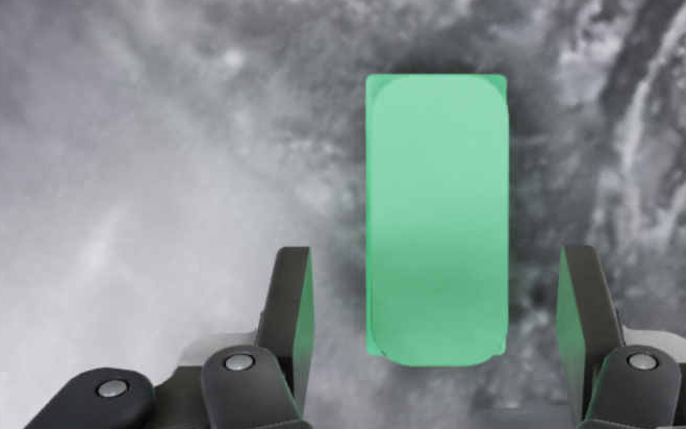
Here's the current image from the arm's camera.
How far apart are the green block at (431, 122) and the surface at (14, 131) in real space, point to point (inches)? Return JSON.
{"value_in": 4}
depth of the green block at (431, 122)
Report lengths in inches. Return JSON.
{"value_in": 9}
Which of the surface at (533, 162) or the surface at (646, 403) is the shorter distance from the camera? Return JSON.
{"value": "surface at (646, 403)"}
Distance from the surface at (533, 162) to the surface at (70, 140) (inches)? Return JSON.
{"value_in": 4}
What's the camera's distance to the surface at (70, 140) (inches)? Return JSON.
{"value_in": 10}
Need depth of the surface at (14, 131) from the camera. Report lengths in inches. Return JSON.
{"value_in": 10}
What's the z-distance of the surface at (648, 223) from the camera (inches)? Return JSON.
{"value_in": 10}
